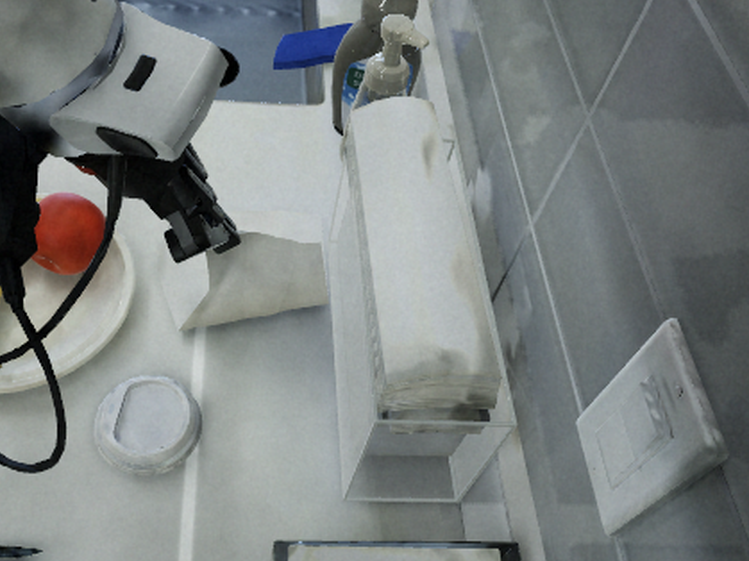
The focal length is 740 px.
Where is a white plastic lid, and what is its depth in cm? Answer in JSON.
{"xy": [136, 426], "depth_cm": 62.5}
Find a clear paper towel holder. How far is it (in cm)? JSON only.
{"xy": [431, 454], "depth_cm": 53.6}
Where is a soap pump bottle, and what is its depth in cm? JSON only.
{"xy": [394, 31], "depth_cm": 69.8}
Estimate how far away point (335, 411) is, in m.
0.661
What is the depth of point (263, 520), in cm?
60.0
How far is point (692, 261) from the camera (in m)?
0.346
